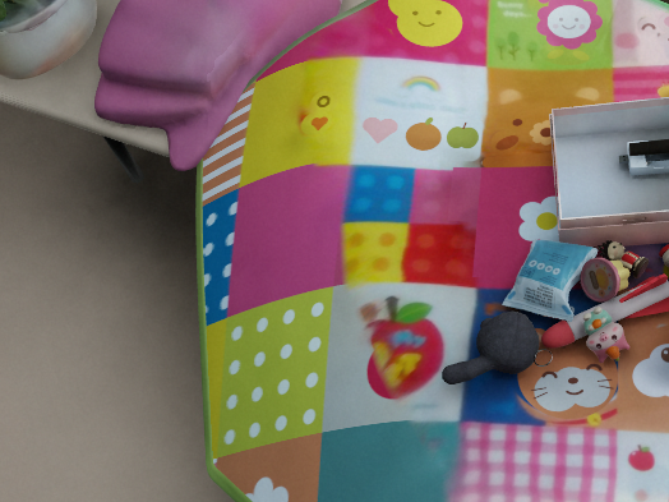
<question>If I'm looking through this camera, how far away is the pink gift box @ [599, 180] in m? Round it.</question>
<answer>Approx. 1.5 m</answer>
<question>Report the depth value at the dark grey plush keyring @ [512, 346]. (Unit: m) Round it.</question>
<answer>Approx. 1.3 m</answer>
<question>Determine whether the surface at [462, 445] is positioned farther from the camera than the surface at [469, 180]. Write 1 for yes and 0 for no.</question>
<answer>0</answer>
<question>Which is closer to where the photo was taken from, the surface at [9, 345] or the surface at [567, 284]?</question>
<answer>The surface at [567, 284]</answer>
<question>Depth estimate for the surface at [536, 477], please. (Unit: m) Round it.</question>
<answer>Approx. 1.3 m</answer>
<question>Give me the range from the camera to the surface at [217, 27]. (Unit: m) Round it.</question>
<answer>Approx. 1.7 m</answer>
